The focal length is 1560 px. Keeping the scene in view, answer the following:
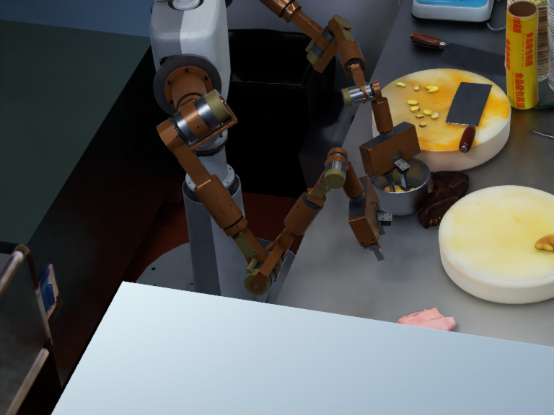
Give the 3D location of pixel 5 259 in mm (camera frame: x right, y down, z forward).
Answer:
(-711, 135, 4071)

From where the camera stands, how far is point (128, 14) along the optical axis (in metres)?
4.969

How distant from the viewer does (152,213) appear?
4998mm

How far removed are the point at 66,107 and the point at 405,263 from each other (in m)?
1.224

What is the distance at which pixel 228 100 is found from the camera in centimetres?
515.7

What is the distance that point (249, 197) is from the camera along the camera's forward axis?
543.8 cm

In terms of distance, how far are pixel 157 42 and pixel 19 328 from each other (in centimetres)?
86.6

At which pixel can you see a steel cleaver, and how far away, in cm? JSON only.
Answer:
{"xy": [464, 97], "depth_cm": 428.3}

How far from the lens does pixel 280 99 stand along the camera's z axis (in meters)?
5.096

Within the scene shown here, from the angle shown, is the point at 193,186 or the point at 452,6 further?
the point at 452,6

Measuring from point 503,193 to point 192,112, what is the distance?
2.930 feet

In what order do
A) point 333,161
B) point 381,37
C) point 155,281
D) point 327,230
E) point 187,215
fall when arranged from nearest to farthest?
point 333,161 → point 327,230 → point 187,215 → point 155,281 → point 381,37

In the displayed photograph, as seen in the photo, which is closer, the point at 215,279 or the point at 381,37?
the point at 215,279

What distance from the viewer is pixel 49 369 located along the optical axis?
174.36 inches

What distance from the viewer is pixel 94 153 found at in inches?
176.02

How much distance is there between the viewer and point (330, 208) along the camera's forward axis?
4.095 meters

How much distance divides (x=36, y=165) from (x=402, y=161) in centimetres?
105.8

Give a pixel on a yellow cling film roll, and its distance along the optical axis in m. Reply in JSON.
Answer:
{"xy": [519, 32], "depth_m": 4.181}

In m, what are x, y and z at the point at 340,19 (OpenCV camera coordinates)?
(0.171, -0.508, 4.207)
